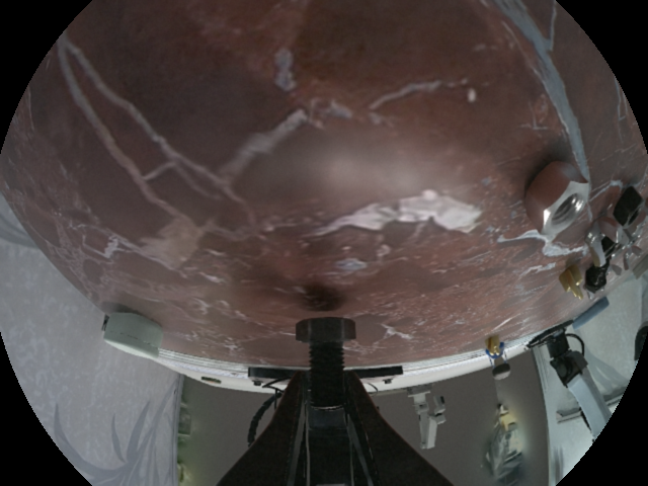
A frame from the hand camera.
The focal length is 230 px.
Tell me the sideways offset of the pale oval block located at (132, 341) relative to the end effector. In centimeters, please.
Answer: 13.5 left
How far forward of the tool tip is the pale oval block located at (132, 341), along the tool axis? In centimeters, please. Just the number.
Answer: 2.2
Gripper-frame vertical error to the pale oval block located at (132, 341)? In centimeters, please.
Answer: 1.6 down
